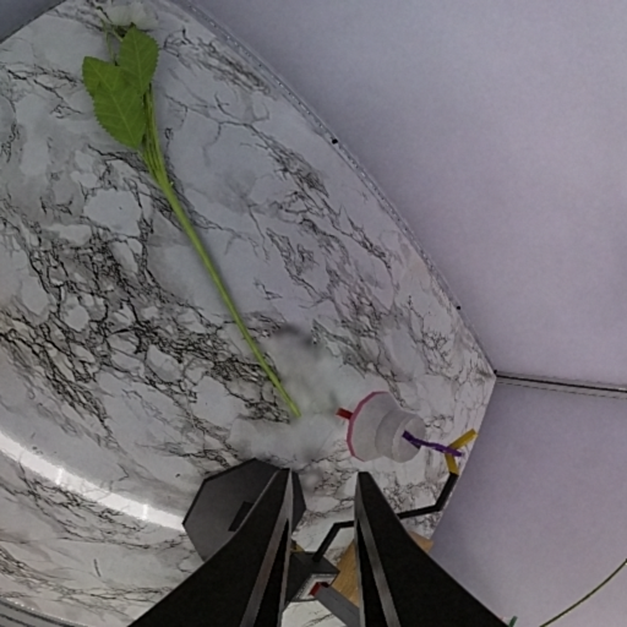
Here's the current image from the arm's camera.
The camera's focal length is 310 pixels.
[request] I'd like the distance from the camera to the white flared cylinder at x=379, y=419. [cm]
[reply] That's 24.7 cm.
[request] What distance separates the surface at x=315, y=532 from the camera in cm?
[reply] Looks like 36.9 cm.
[request] How far is the black support at x=296, y=572 from where the picture was taken in cm?
[reply] 20.2 cm from the camera.
